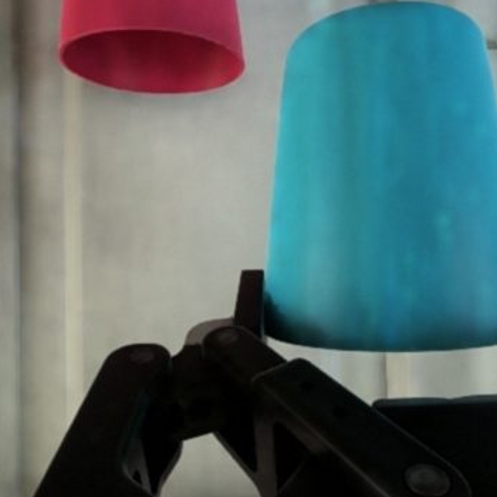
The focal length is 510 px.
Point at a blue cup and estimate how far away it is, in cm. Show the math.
Pixel: (367, 229)
Edge pixels: (399, 1), (399, 352)
Apparent size = 352 - 1 = 351 px
True size: about 8.3 cm
Distance from the camera = focal length * true size / apparent size = 510 * 8.3 / 351 = 12.1 cm
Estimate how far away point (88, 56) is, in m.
0.23
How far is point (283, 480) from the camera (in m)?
0.10
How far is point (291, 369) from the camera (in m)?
0.10
